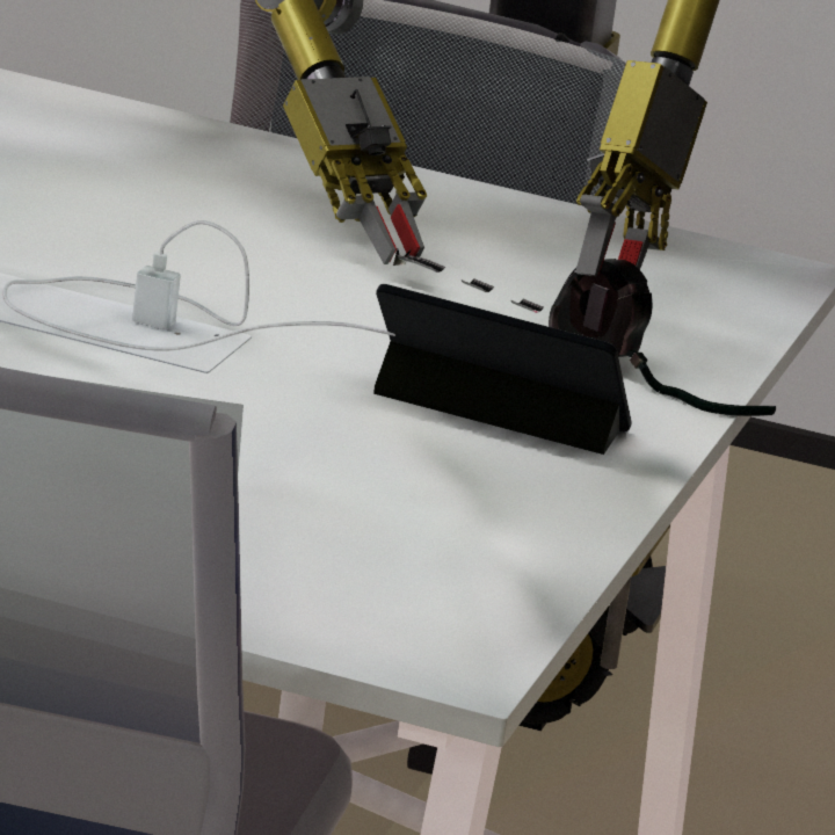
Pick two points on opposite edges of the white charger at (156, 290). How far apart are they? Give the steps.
Real size ≈ 6.7 cm
Endpoints: (153, 327), (160, 255)
Apparent size = √((160 − 153)² + (327 − 255)²) = 72 px
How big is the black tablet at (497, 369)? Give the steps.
Real size ≈ 23.2 cm
Endpoints: (389, 341), (628, 404)
Apparent size = √((628 − 389)² + (404 − 341)²) = 247 px
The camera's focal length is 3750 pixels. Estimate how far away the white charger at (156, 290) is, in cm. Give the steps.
Distance from the camera = focal length × real size ÷ apparent size = 3750 × 6.7 ÷ 72 = 349.0 cm
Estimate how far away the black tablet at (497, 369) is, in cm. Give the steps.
Distance from the camera = focal length × real size ÷ apparent size = 3750 × 23.2 ÷ 247 = 352.2 cm
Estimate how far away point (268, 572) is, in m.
3.027
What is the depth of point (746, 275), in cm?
387.1
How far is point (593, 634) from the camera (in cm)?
447.4
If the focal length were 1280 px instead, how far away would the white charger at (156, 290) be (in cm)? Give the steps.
Distance from the camera = focal length × real size ÷ apparent size = 1280 × 6.7 ÷ 72 = 119.1 cm
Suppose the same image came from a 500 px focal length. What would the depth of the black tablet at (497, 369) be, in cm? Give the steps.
Distance from the camera = focal length × real size ÷ apparent size = 500 × 23.2 ÷ 247 = 47.0 cm
